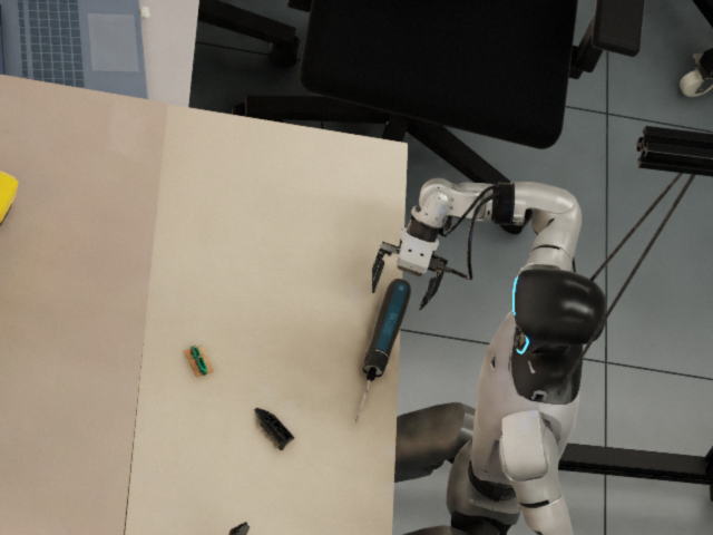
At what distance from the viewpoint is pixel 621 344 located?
18.319 feet

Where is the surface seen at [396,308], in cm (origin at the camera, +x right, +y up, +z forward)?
(6.3, -6.5, 450.6)

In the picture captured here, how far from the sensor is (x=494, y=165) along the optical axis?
18.835 feet

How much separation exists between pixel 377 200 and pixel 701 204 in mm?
1333

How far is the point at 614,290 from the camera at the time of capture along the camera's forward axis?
564.8cm

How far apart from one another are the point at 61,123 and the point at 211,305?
404mm

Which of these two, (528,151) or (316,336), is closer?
(316,336)

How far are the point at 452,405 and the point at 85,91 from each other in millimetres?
794

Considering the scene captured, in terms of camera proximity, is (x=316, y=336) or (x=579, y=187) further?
(x=579, y=187)

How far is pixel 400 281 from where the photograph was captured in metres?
4.535

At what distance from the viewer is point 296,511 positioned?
4.327 metres

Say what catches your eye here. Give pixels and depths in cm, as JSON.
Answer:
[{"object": "electric screwdriver", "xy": [397, 293], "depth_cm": 452.0}]

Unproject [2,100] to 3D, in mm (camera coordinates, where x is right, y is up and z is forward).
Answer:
(-577, 272, 4594)

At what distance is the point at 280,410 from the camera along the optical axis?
4.411 m

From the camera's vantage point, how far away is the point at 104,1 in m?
4.906

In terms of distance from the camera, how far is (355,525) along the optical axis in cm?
433.6

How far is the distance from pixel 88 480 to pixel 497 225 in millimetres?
1606

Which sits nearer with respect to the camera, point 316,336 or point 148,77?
point 316,336
